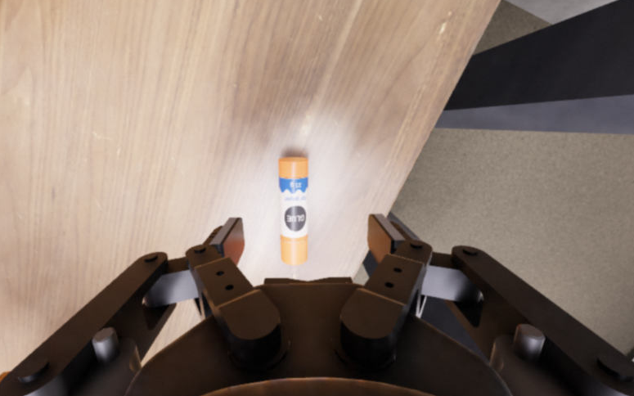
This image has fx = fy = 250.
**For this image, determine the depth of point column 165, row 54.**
200 mm

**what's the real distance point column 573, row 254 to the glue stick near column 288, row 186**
1758 mm

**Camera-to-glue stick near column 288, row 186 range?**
220 mm

